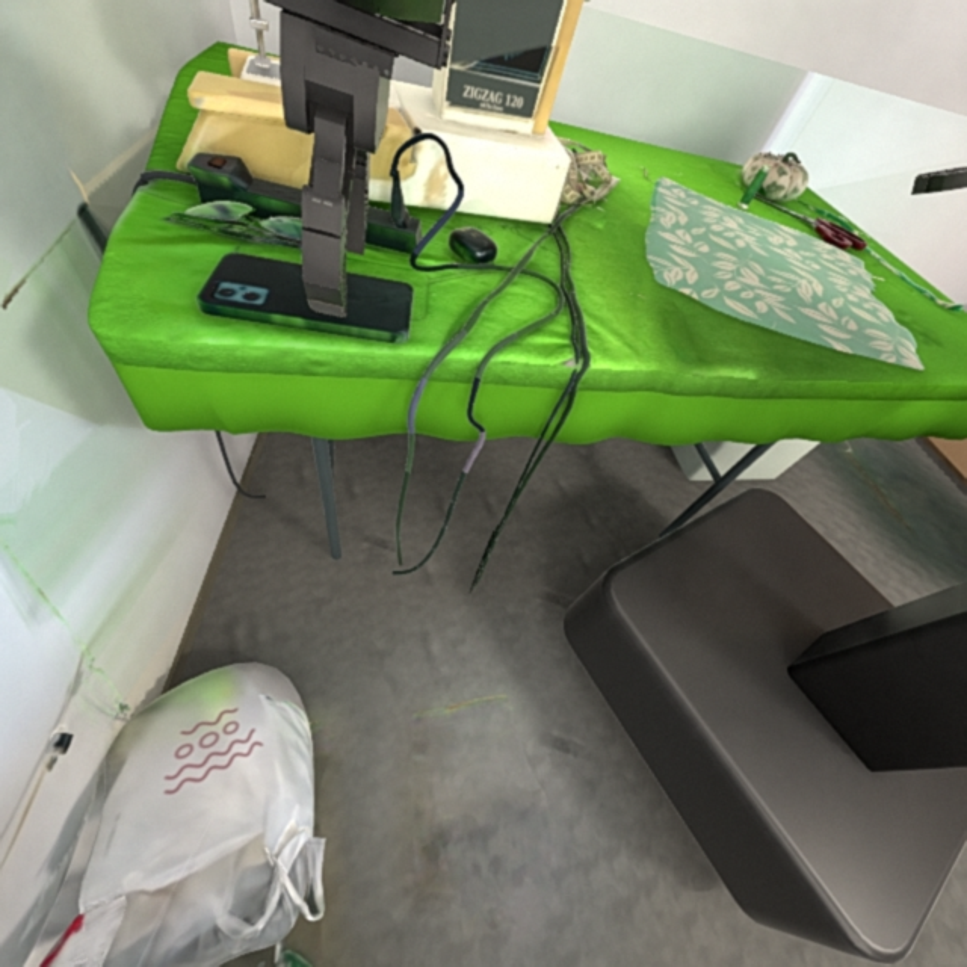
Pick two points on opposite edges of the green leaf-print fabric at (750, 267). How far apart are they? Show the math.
True span ≈ 40.5 cm
Edges: (648, 226), (909, 331)
Span in pixels = √((909 − 648)² + (331 − 226)²) = 281 px
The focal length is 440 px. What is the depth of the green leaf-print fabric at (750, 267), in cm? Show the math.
Depth = focal length × true span ÷ span in pixels = 440 × 40.5 ÷ 281 = 63.4 cm
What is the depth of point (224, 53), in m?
0.733
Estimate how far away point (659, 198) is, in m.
0.744
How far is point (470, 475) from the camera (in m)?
1.276
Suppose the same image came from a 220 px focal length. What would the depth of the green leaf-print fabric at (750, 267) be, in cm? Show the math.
Depth = focal length × true span ÷ span in pixels = 220 × 40.5 ÷ 281 = 31.7 cm
